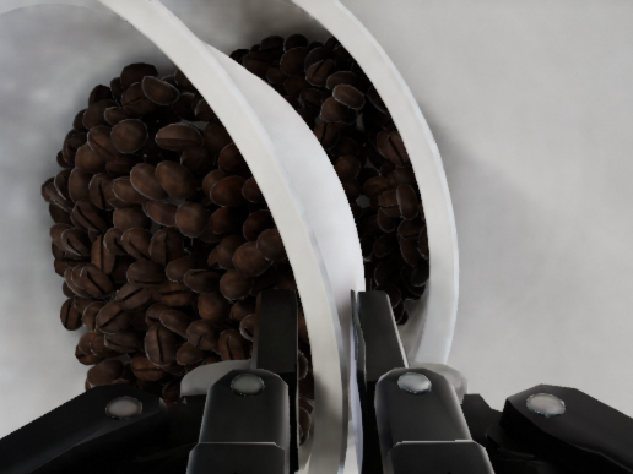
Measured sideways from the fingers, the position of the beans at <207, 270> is 2.6 cm left.
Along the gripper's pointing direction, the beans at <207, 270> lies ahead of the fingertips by 3.4 cm.
